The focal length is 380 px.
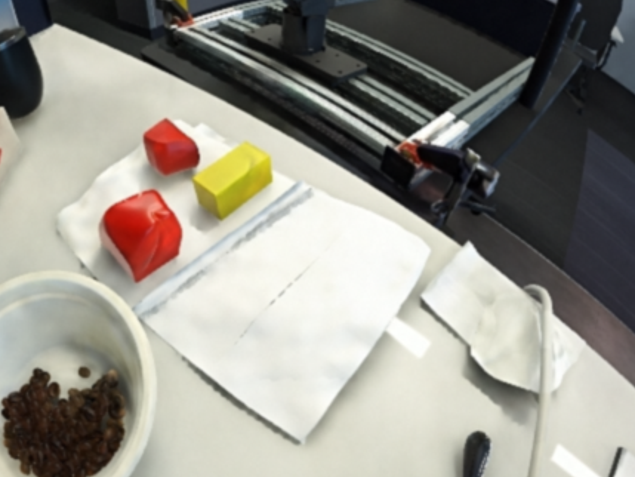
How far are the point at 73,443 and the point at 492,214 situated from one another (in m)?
0.43

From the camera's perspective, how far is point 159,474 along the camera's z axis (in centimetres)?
18.1

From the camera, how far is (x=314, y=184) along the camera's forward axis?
1.124 ft

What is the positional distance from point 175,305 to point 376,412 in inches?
6.12

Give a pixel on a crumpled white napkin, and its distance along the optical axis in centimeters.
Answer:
(469, 282), 29.7 centimeters

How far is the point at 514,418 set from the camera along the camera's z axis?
23.1 cm

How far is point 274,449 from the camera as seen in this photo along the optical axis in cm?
20.3

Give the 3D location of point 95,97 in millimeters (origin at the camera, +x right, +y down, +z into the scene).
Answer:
(-281, -187, 404)

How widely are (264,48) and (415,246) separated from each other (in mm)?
404

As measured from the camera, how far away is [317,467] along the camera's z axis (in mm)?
200

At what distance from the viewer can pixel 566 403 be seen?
9.43 inches

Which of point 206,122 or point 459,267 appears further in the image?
point 206,122

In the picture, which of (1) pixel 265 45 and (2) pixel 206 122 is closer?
(2) pixel 206 122

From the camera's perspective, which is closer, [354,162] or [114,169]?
[114,169]

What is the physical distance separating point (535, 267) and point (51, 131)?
1697 mm

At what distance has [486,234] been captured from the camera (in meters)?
1.53

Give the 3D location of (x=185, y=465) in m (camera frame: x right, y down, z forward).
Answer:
(-0.075, 0.137, 0.188)

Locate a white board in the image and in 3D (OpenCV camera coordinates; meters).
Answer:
(617,476), at (0.255, 0.187, 0.197)

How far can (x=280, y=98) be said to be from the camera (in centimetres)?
47.6
